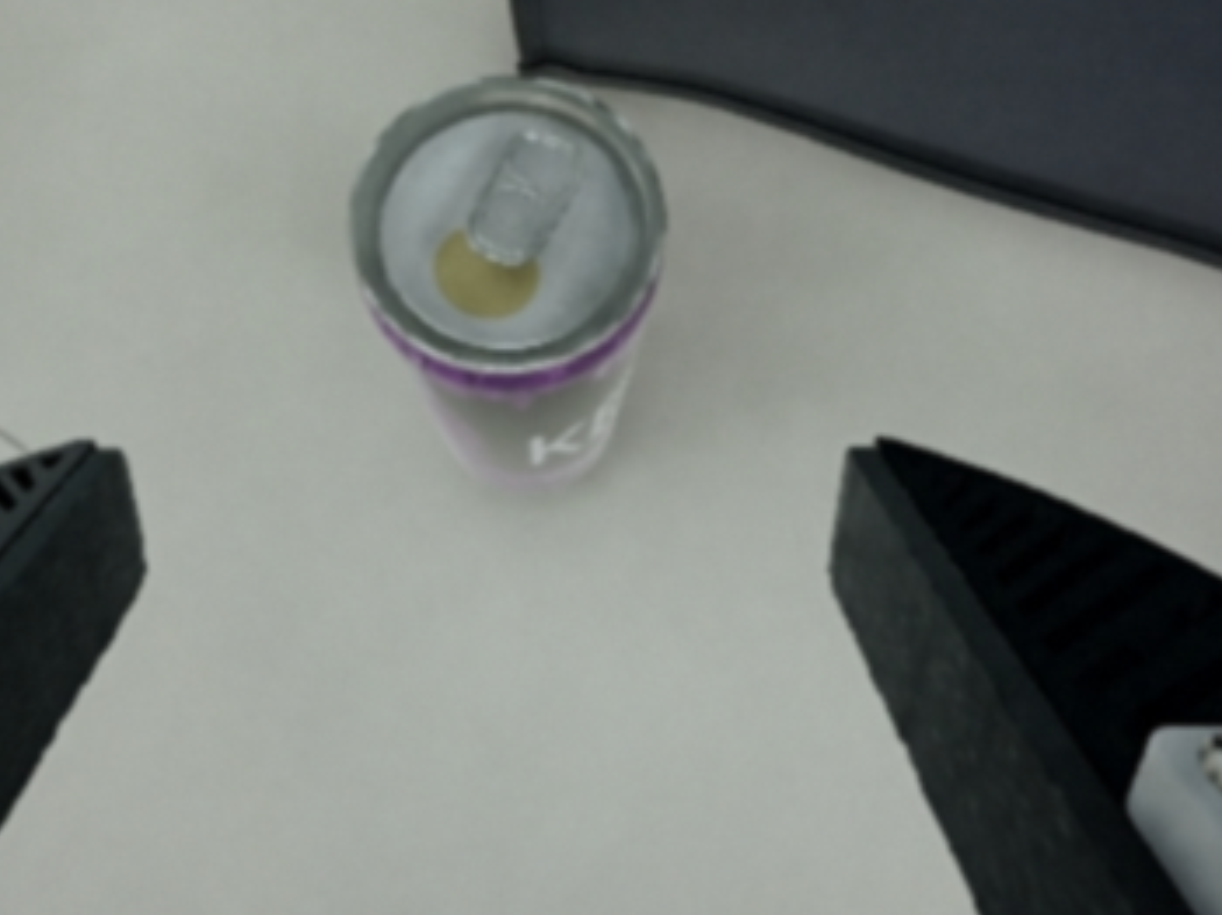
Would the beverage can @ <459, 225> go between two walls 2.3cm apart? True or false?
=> false
